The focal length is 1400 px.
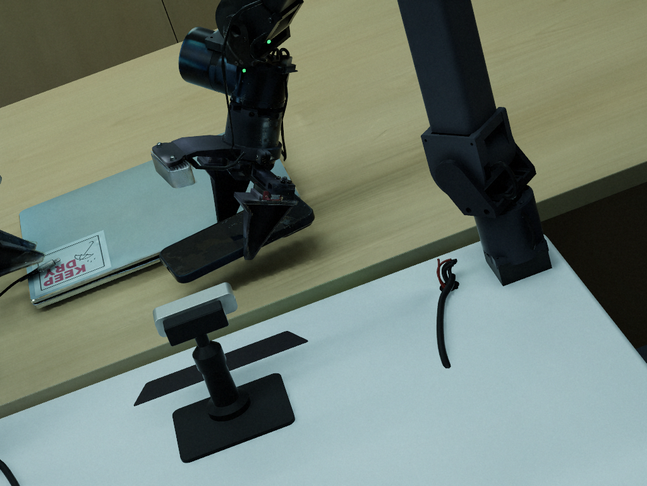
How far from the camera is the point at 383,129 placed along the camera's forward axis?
67.01 inches

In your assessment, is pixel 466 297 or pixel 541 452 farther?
pixel 466 297

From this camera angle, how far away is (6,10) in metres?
3.189

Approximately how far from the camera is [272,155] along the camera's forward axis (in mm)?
1452

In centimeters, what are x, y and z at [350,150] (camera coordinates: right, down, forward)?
(3.2, -11.1, 168.2)

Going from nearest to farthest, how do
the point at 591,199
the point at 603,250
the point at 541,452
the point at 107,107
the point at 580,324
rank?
1. the point at 541,452
2. the point at 580,324
3. the point at 591,199
4. the point at 603,250
5. the point at 107,107

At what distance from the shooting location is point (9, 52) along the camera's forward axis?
3.235 m

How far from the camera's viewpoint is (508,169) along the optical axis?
1286 millimetres

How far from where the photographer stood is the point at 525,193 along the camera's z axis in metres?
1.341

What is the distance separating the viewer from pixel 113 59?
129.74 inches

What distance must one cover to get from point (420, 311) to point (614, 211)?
507mm

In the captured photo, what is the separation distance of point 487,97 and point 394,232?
0.245 meters

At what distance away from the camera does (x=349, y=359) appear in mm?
1329

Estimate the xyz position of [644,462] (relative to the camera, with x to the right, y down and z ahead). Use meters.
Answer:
(0.250, 0.171, 1.090)

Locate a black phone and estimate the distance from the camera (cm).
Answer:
[189, 263], 147.1 cm

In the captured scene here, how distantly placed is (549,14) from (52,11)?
1.667 m

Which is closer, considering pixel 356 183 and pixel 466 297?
pixel 466 297

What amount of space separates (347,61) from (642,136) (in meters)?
0.512
